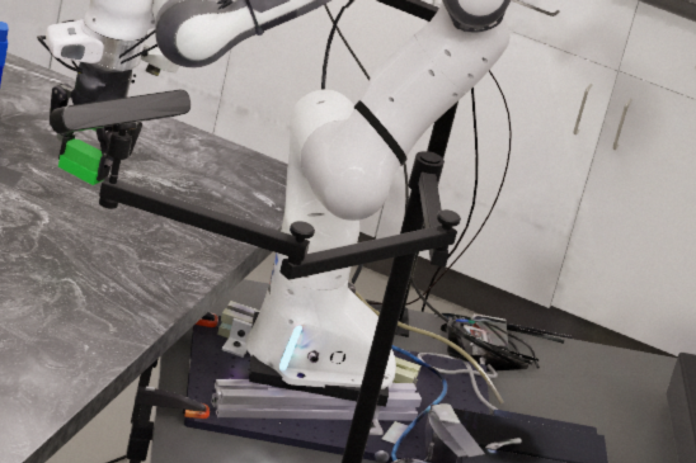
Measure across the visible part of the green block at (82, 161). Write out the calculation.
Physical span ≈ 4.8 cm
Opposite edges: (76, 176), (91, 145)
Span in pixels = √((91 − 76)² + (176 − 145)²) = 34 px
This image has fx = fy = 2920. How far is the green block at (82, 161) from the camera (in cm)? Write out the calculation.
Depth = focal length × physical span ÷ span in pixels = 2920 × 4.8 ÷ 34 = 412.2 cm
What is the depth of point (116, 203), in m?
3.511
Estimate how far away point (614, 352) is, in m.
4.610
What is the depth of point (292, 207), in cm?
415.4
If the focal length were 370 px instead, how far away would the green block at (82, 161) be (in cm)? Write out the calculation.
Depth = focal length × physical span ÷ span in pixels = 370 × 4.8 ÷ 34 = 52.2 cm
